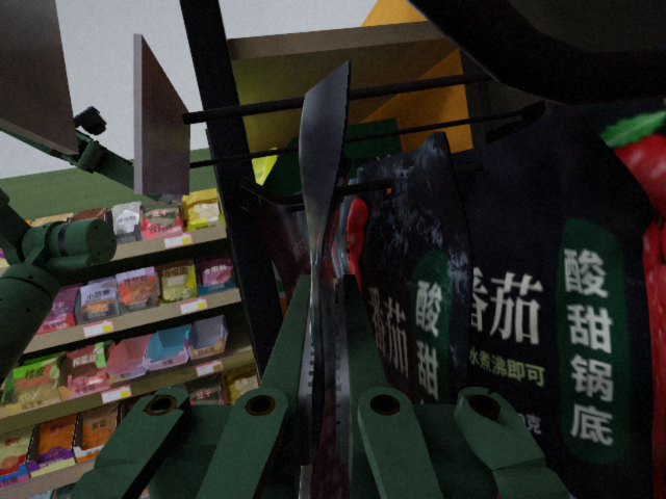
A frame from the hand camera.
Of pixel (560, 245) and pixel (522, 437), the one sitting further away is pixel (560, 245).
Measured point to point, pixel (359, 496) and pixel (402, 318) are 79 mm apart.
Pixel (560, 245) and pixel (522, 437) sit about 107 mm from each other.
From the viewpoint of this photo, pixel (580, 431) is 158 mm away.
